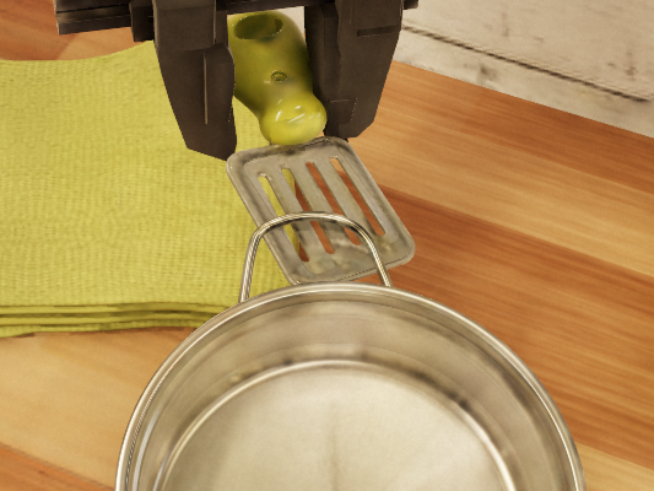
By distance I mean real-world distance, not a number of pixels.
### Measure how far the point at (46,320) and the point at (244,309) are from each other. Tell me briefly.
Just about 8.3 centimeters.

### What distance separates the point at (171,275) from the point at (338,395)? Tell me briefly.
About 6.6 centimeters, straight-line.

### What's the distance from my viewpoint to the point at (349,354)? Tell me briefly.
About 40.2 centimeters from the camera.

### So is the point at (68,102) further from the camera than 38 centimeters, would you say?
Yep.

### distance from camera to the point at (46,320)? Tell me briefly.
About 44.0 centimeters.

### How far is the point at (349,354) away from the point at (68,102)? Tell me briefly.
About 12.9 centimeters, straight-line.

### The point at (244,309) or the point at (171,275): which one is farther away from the camera? Tell me briefly.
That would be the point at (171,275).

